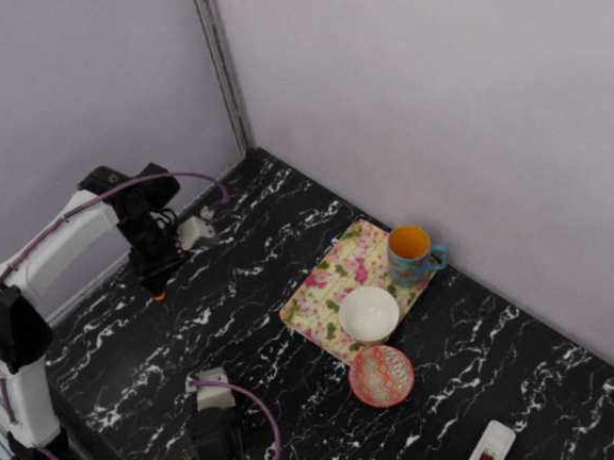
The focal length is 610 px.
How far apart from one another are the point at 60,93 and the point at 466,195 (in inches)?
29.42

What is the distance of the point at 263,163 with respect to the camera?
1492 millimetres

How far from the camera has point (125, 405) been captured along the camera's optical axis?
3.884 feet

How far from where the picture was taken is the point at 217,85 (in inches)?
53.73

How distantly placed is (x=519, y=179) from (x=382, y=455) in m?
0.536

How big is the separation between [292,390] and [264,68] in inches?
25.68

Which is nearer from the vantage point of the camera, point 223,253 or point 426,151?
point 426,151

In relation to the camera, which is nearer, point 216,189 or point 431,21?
point 431,21

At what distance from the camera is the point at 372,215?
139.7 cm

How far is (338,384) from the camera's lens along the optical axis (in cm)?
115.6

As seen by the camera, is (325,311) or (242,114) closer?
(325,311)

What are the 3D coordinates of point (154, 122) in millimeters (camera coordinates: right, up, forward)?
(-322, 226, 1292)

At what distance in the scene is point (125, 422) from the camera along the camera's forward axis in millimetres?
1165

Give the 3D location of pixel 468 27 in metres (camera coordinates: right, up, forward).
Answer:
(0.222, 0.279, 0.828)

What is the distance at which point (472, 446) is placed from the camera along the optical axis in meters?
1.063

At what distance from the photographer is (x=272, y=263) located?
1327 mm

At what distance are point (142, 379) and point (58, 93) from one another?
22.11 inches
